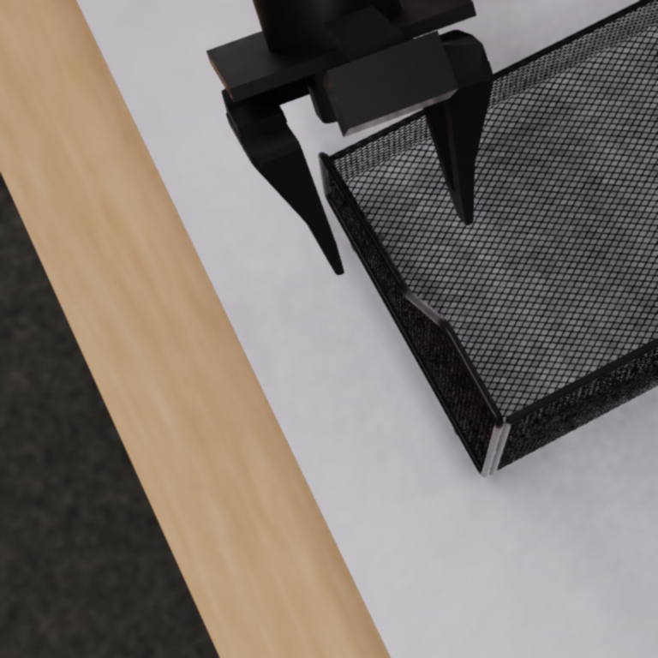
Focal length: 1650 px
[INFO] distance camera to the black wire mesh basket located at (415, 325): 31.5 inches.
[INFO] range the spot at pixel (192, 635) to the black wire mesh basket located at (415, 325): 29.2 inches.
[INFO] the spot at pixel (503, 132) depth (from camera): 34.3 inches.
